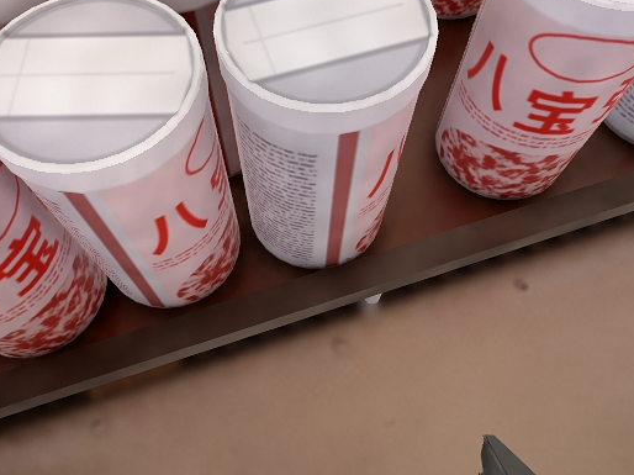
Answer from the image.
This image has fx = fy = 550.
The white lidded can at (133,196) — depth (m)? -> ~0.157 metres
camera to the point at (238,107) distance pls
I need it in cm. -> ~16.8 centimetres
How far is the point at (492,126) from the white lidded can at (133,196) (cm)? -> ~15.0 centimetres
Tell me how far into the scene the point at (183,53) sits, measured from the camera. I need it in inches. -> ~6.1 inches
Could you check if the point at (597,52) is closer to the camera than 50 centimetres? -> Yes
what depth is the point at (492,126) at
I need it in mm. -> ~231 millimetres
